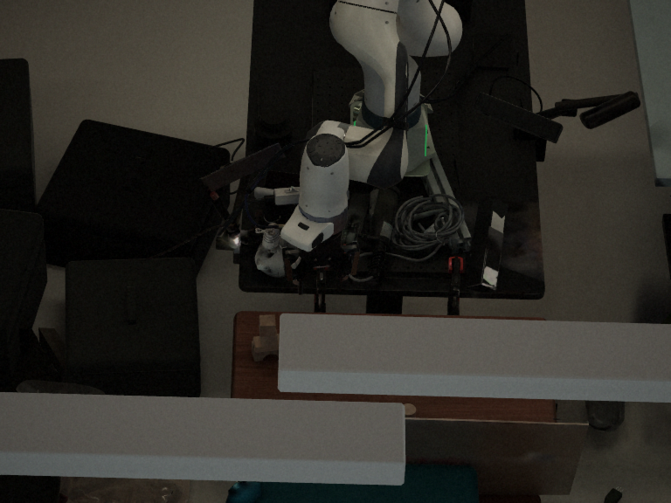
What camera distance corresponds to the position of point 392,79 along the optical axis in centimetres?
430.7

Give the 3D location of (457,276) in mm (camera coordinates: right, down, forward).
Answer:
(237, 48, 4712)

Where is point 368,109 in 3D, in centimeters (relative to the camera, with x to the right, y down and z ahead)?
(6.5, -28.2, 482.1)

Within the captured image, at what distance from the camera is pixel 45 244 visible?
5.73 meters

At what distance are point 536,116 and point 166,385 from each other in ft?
4.02

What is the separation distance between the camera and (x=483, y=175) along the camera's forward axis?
498.3 centimetres

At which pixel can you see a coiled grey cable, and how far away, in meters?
(426, 237), 4.770 meters

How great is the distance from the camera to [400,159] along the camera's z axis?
14.147ft

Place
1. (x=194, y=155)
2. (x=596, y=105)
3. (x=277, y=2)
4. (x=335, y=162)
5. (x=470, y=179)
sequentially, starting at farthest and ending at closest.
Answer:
(x=194, y=155) > (x=277, y=2) > (x=470, y=179) > (x=596, y=105) > (x=335, y=162)

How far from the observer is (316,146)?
4.25m

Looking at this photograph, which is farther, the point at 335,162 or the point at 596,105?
the point at 596,105

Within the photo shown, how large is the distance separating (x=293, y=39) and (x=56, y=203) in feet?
2.52

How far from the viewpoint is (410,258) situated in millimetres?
4783

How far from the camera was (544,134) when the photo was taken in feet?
15.25

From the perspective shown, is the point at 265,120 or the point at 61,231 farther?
the point at 61,231

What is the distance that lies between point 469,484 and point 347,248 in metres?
0.48

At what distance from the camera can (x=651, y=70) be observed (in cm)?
507.4

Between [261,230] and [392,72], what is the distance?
20.13 inches
